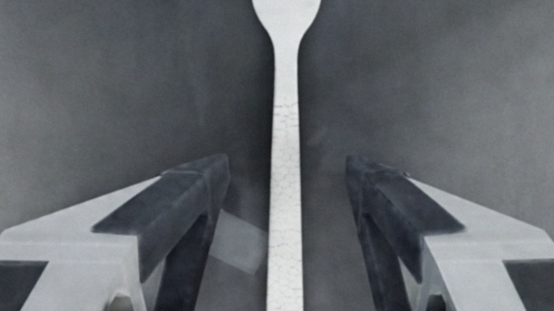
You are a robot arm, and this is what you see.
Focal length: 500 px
tool tip to the white fork at (289, 16) ... 2.1 inches
pixel (192, 147) lateral side relative to the gripper ... left
forward fingertip travel left to pixel (192, 147) ... 1.0 inches
pixel (309, 51) side-to-side offset relative to the gripper ... right: 0.3 inches
